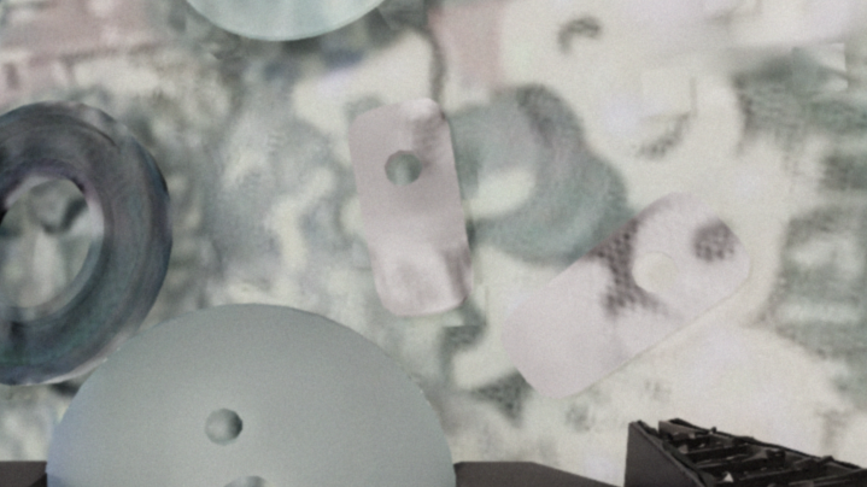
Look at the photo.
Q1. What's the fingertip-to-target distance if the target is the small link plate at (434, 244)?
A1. That's about 1.8 inches.

